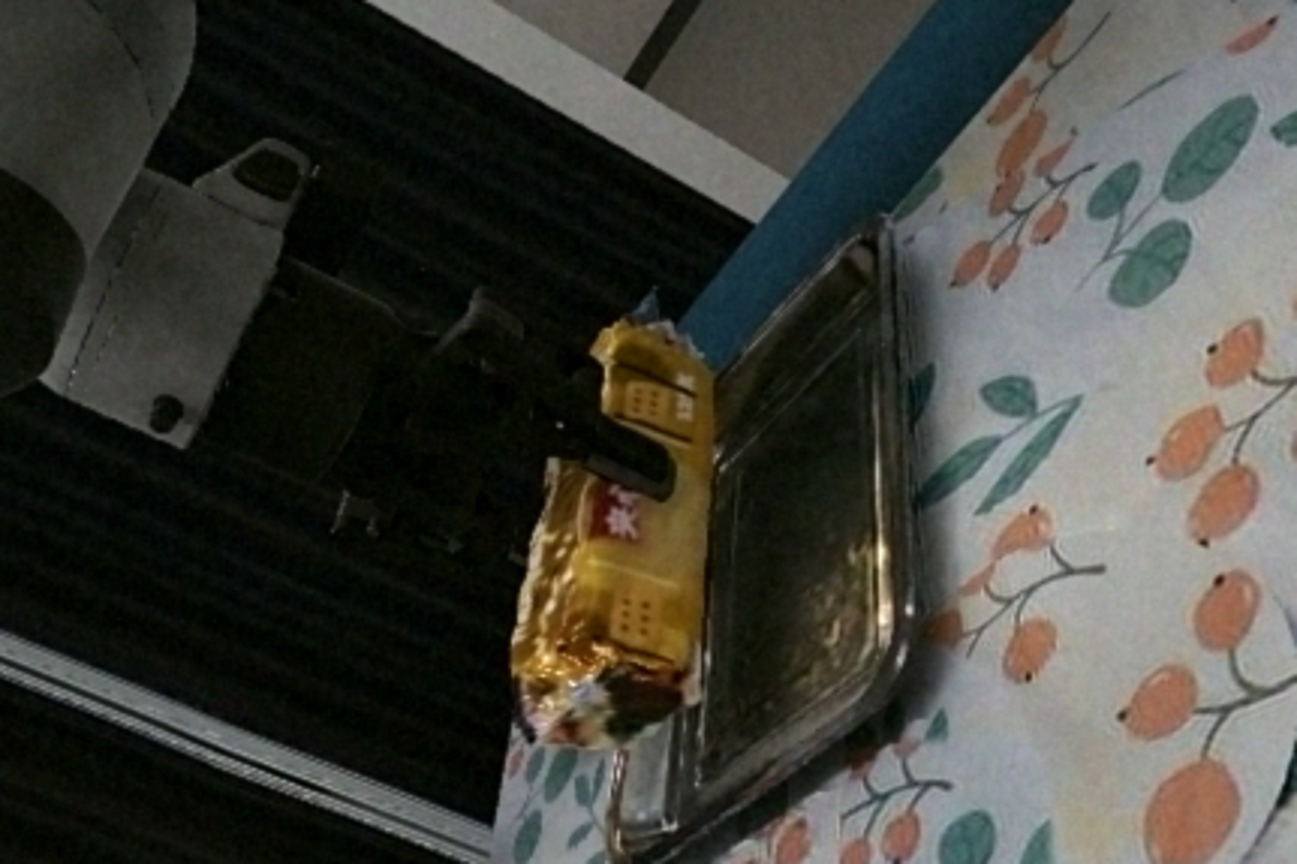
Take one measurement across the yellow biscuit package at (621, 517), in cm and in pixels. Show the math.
True size ≈ 6.6 cm
Endpoints: (541, 513), (707, 522)
Size in the image = √((707 - 541)² + (522 - 513)²) = 166 px
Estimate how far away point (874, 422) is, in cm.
54.0
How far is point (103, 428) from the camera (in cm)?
97.8
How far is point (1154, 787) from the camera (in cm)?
33.3
